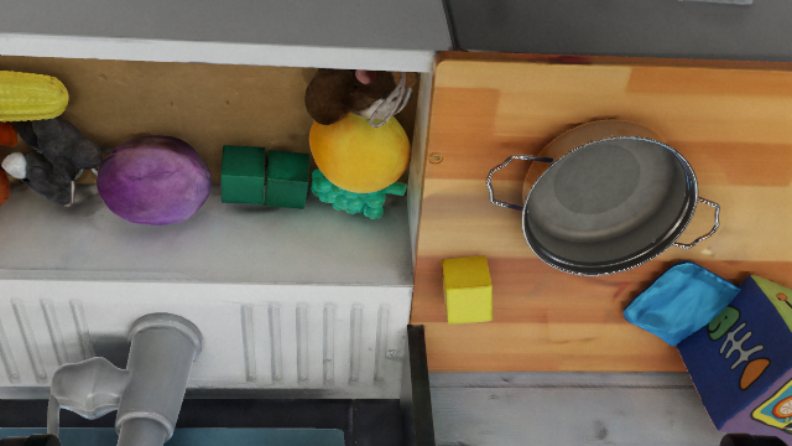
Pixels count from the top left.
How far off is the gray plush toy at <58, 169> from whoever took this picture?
525 mm
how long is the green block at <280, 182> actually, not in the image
41 mm
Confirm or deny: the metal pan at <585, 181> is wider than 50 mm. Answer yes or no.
Yes
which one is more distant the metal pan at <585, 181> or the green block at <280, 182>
The green block
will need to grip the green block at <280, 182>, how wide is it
29 mm
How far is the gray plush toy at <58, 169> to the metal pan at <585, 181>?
341 mm
